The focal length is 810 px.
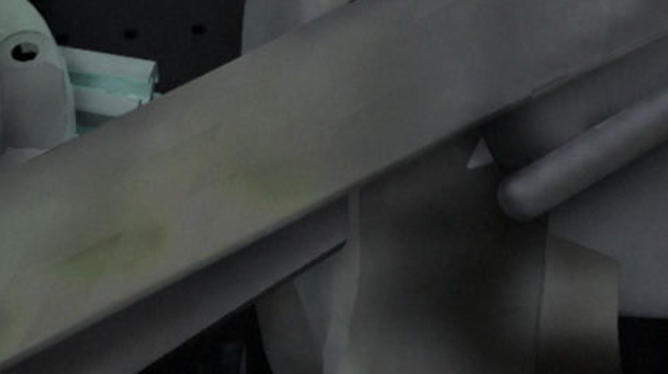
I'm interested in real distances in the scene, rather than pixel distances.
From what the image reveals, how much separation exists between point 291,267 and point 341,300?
11mm

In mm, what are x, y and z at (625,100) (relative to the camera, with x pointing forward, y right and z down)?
(167, 58, -17)

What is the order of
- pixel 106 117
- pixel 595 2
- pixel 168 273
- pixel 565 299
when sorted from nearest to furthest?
pixel 168 273
pixel 565 299
pixel 595 2
pixel 106 117

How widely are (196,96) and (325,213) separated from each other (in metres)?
0.03

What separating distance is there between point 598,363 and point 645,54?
67 mm

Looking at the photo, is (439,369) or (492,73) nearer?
(439,369)

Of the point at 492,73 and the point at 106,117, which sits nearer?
the point at 492,73

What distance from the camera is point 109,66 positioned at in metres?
0.26

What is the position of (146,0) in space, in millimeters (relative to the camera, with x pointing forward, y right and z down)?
(313, -73, -72)

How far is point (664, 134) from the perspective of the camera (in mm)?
163

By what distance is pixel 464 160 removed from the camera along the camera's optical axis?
161 millimetres

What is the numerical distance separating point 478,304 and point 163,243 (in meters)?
0.06

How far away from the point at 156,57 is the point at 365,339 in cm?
18.8

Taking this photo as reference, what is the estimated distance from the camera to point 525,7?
0.17 meters

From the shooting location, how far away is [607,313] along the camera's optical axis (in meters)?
0.15

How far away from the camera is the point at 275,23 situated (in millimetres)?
196

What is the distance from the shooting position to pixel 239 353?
14.7 cm

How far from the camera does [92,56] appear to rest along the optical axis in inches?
10.30

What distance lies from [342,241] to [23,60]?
150 millimetres

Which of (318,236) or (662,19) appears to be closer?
(318,236)

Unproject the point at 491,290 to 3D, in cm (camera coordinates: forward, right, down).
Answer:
(14.7, 2.8, 1.9)

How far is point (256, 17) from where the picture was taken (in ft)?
0.69

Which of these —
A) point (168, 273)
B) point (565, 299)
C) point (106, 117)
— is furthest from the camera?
point (106, 117)
